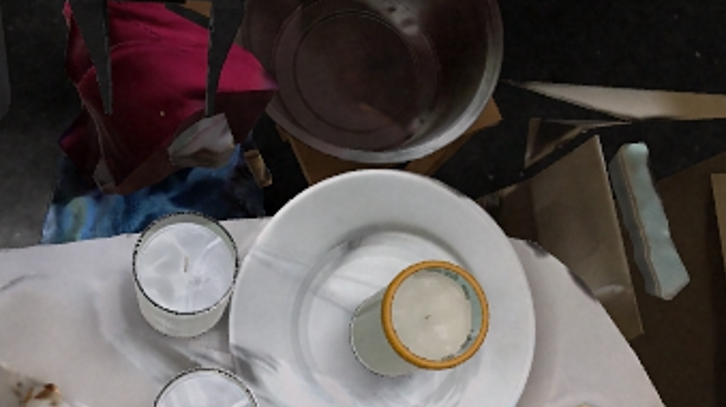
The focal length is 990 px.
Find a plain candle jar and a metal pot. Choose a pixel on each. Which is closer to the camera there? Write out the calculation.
Plain candle jar: pixel (174, 277), depth ~ 68.3 cm
Metal pot: pixel (386, 46), depth ~ 128.6 cm
Comparison: 68.3 < 128.6
Answer: plain candle jar
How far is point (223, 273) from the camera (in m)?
0.690
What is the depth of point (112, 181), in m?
0.931
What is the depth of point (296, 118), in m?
1.240
